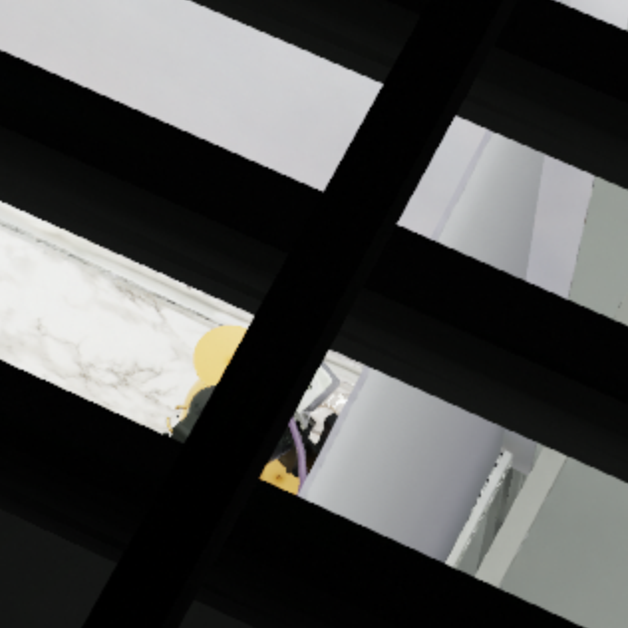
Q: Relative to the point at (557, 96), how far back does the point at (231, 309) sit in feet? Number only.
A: 7.5
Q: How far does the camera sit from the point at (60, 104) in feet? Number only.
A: 5.5
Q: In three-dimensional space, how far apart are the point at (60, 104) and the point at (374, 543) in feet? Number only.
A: 0.9
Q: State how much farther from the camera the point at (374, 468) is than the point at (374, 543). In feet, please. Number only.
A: 5.3
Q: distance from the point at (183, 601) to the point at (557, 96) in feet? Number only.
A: 1.1
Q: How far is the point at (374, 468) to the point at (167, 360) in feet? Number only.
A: 2.7
